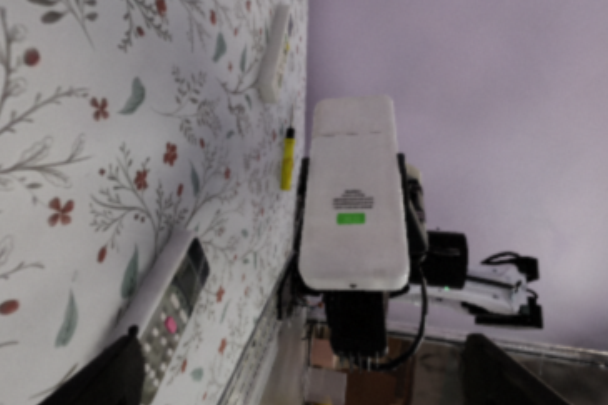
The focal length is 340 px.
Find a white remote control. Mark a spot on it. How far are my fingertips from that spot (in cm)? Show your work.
Where the fingertips would meet: pixel (304, 355), depth ≈ 9.3 cm
White remote control: pixel (368, 257), depth ≈ 16.8 cm
Forward = object depth - fingertip depth = 16.8 - 9.3 = 7.5 cm
Right of the fingertips ≈ 3.2 cm
Down from the fingertips ≈ -1.4 cm
Distance = √(forward² + right² + down²) = √(7.5² + 3.2² + (-1.4)²) = 8.3 cm
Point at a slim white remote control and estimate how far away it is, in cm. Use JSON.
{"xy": [275, 47], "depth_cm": 42.9}
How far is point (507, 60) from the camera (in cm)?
71.7
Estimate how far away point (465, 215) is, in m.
0.825
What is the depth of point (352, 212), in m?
0.185
